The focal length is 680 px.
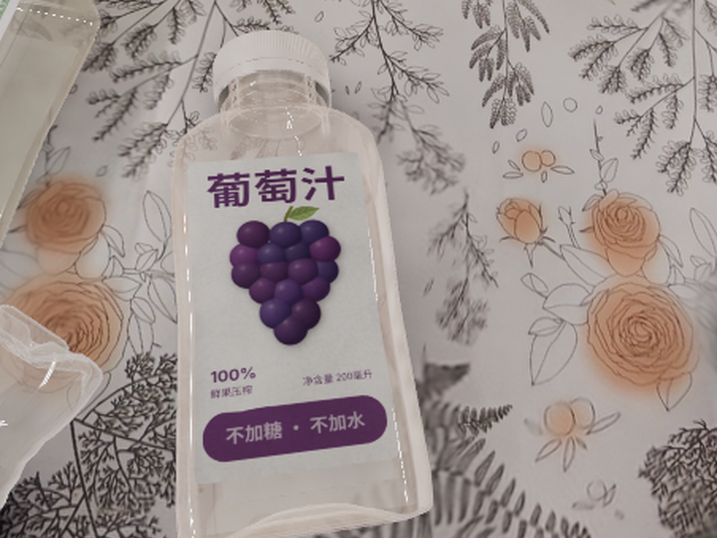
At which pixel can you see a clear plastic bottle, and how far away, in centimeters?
(284, 315), 19.1 centimeters

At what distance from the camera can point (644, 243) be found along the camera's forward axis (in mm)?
246

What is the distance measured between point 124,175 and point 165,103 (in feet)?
0.11

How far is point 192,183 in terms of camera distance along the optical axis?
20.5 cm

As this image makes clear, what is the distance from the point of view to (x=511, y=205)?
0.821 feet

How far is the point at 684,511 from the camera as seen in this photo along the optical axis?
21.0cm

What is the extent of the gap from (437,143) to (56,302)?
14.4 cm

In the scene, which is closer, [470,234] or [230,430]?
[230,430]

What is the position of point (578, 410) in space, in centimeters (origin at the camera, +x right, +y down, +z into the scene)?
(7.3, 4.7, 22.2)

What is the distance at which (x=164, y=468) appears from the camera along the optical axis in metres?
0.21

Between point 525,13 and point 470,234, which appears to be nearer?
point 470,234

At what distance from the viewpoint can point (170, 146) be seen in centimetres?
25.6

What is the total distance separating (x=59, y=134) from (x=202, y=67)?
0.188 ft

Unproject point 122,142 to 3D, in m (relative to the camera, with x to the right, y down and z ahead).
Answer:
(-0.085, -0.046, 0.256)

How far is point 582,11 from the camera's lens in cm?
28.7

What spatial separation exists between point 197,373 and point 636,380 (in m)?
0.14

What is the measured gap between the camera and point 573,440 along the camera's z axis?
8.59 inches
